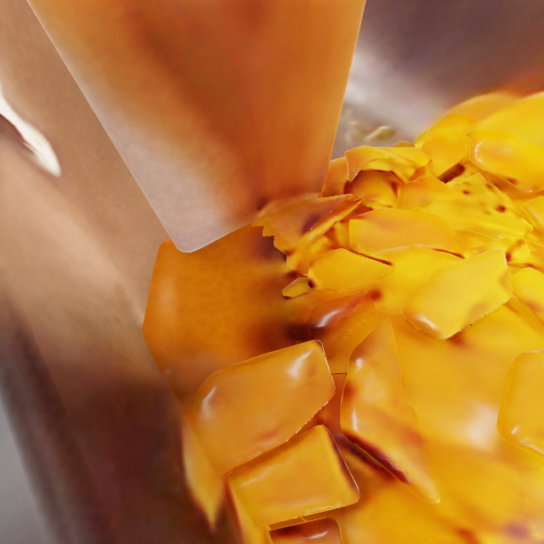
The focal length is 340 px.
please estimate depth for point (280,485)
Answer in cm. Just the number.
10.2
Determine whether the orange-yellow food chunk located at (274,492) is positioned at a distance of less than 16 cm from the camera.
Yes
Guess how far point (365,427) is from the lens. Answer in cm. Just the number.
10.7
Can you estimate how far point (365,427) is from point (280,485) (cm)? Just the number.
3.1
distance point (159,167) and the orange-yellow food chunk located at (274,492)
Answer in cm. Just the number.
11.8
